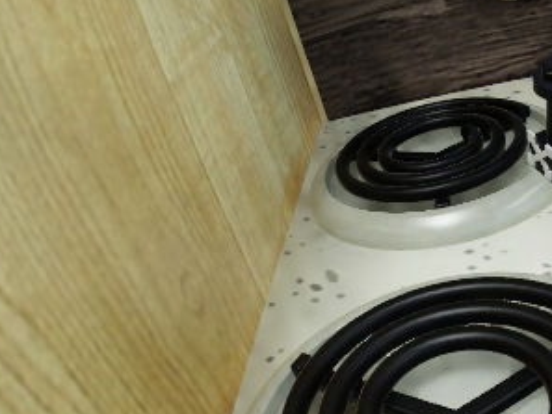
**Question:** Find which of point (32, 325) and point (484, 374) lies farther from the camera.
**Answer:** Point (484, 374).

**Question:** Am I right that point (214, 225) is closer to the camera than point (47, 375), or not? True or false?
**Answer:** False.

**Question:** how far is it point (223, 303) to point (80, 175)
**Answer:** Around 8.0 cm.

**Question:** How far away does point (417, 30) sit from the point where this was shot?
**Answer:** Around 35.7 cm.

**Question:** Give me the depth of point (223, 303).
**Answer:** Around 20.5 cm.

